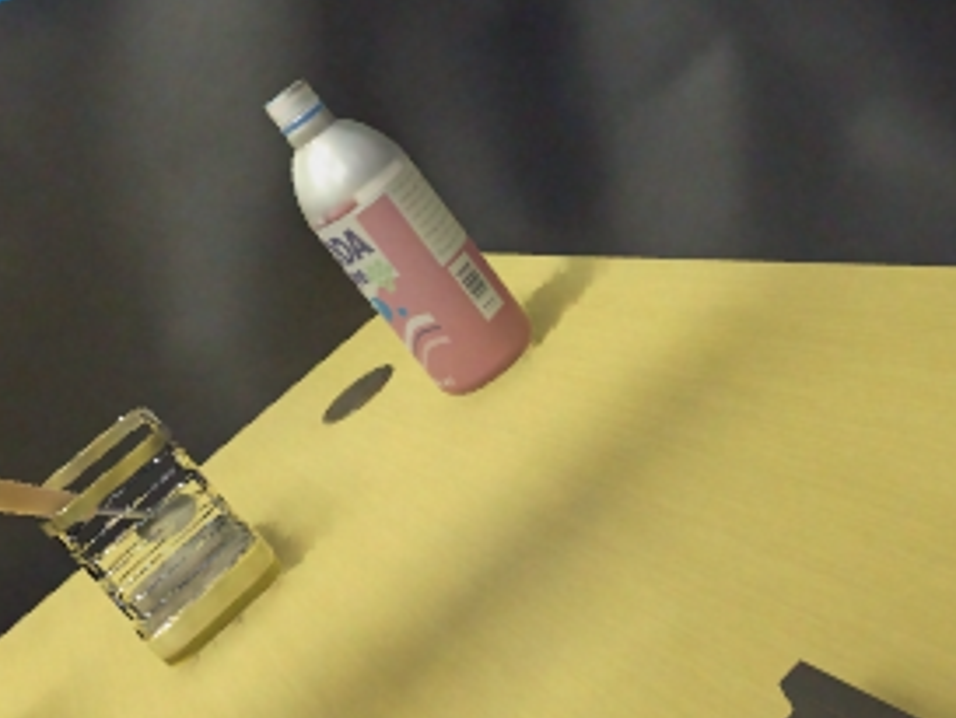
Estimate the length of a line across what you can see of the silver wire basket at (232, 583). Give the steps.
Physical span ≈ 7.8 cm
Opposite edges: (101, 585), (213, 487)
Apparent span = √((213 − 101)² + (585 − 487)²) = 149 px
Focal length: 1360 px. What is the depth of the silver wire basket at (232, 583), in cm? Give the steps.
Distance from the camera = focal length × physical span ÷ apparent span = 1360 × 7.8 ÷ 149 = 71.2 cm
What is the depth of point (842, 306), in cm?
55.4
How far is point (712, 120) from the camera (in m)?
1.159
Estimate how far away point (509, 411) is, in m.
0.694
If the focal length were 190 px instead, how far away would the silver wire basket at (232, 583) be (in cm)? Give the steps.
Distance from the camera = focal length × physical span ÷ apparent span = 190 × 7.8 ÷ 149 = 9.9 cm
